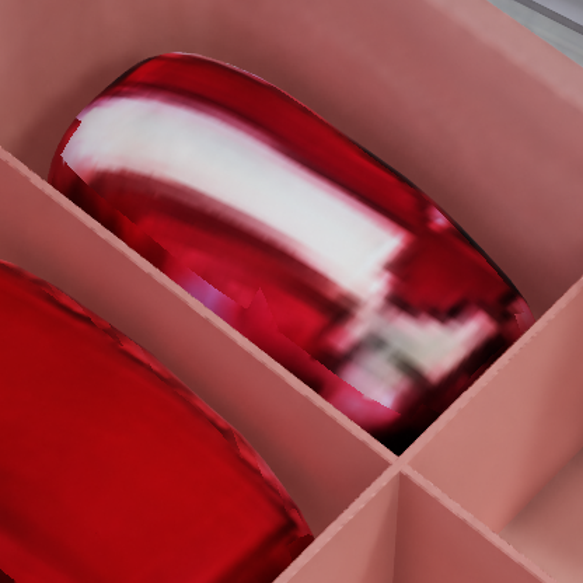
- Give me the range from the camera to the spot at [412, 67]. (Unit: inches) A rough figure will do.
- about 19 inches
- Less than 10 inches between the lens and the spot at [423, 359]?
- no
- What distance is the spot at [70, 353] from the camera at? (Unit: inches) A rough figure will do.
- about 18 inches
